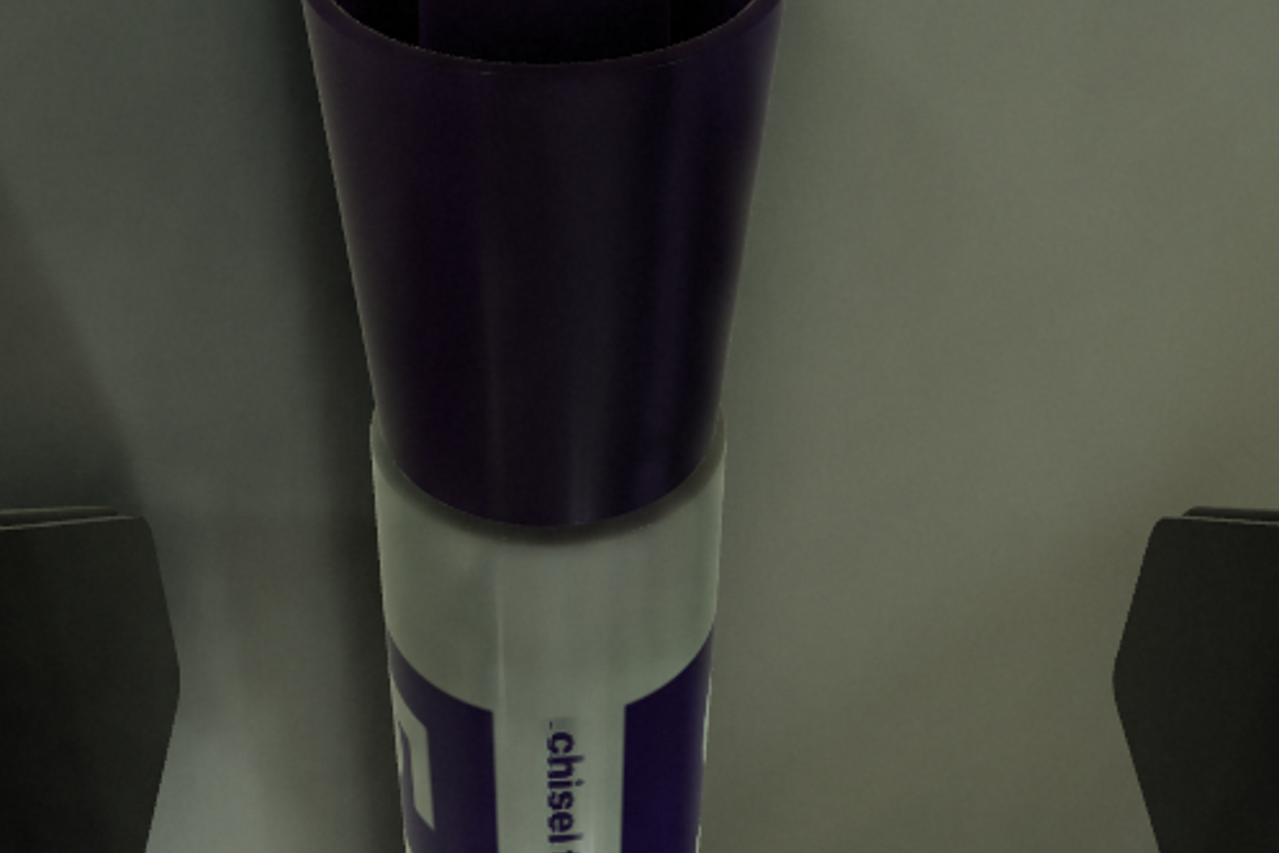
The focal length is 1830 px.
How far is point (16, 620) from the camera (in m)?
0.064
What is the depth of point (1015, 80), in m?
0.102
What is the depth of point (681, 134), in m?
0.065
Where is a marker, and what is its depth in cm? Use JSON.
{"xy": [553, 651], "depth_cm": 8.1}
